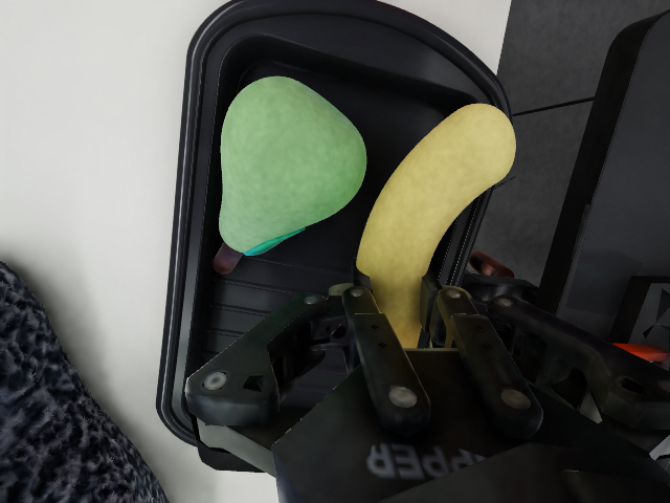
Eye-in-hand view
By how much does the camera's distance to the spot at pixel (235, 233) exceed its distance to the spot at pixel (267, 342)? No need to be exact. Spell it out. Two inches
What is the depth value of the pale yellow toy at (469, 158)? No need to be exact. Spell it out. Five inches
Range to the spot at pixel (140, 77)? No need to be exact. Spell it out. Six inches
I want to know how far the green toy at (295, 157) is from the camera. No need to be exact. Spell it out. Four inches
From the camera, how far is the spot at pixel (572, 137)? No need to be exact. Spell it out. Forty inches
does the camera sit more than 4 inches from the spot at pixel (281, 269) Yes
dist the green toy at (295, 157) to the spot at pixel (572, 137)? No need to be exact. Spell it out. Forty-eight inches
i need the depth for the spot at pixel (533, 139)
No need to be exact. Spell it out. Thirty-nine inches
